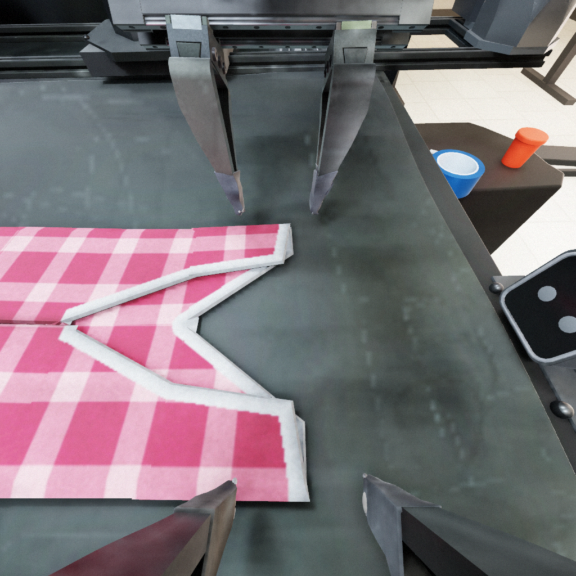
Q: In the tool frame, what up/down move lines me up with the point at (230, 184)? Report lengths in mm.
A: The gripper should go 141 millimeters up.
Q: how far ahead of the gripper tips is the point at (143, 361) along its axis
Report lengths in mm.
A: Around 43 millimeters to go.
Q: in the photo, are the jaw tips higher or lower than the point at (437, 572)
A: The jaw tips are higher in the photo.
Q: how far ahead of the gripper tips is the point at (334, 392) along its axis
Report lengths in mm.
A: Around 39 millimeters to go.
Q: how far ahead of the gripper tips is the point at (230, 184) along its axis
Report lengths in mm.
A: Around 58 millimeters to go.
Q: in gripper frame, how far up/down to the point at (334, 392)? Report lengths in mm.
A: Move the gripper 20 millimeters up.
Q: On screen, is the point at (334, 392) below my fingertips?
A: No.
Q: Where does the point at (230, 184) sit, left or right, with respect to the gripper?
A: From what I can see, left.
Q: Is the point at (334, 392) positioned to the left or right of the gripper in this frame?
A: From what I can see, right.
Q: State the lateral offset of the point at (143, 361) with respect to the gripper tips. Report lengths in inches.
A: That's 3.4 inches to the left.
